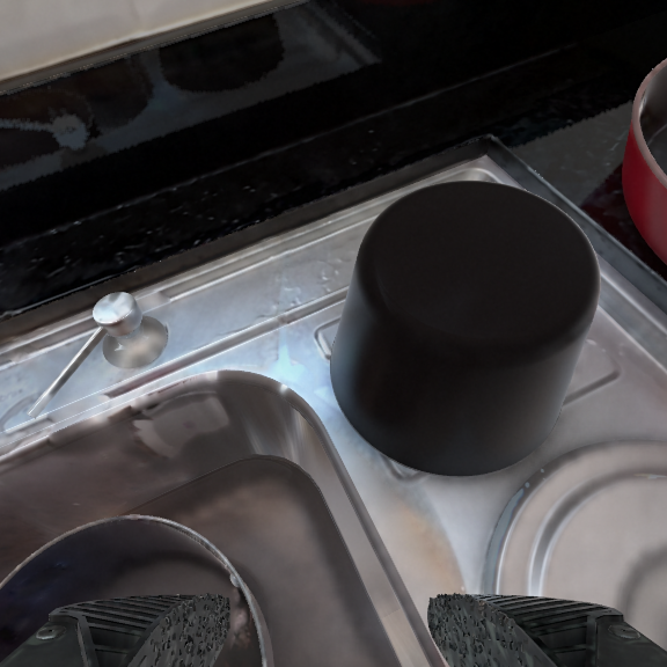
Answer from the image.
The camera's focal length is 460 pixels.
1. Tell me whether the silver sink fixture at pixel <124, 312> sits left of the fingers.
yes
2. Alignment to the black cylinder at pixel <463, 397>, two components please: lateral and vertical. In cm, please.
6.1 cm to the right, 6.1 cm up
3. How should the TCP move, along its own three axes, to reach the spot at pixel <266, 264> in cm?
3.9 cm to the left, 16.2 cm up, 17.9 cm forward
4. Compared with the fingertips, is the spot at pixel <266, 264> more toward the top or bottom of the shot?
top
